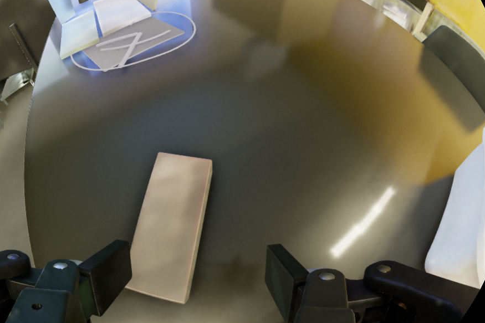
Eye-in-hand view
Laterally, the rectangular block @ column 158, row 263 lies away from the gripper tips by 34 millimetres to the left.
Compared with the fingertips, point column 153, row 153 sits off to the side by 56 millimetres to the left.
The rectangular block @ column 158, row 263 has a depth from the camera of 138 millimetres.
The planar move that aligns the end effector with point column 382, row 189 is 209 millimetres to the right and 17 millimetres up.
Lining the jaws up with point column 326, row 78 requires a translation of 187 millimetres to the right and 187 millimetres up.
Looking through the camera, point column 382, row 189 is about 189 millimetres away.
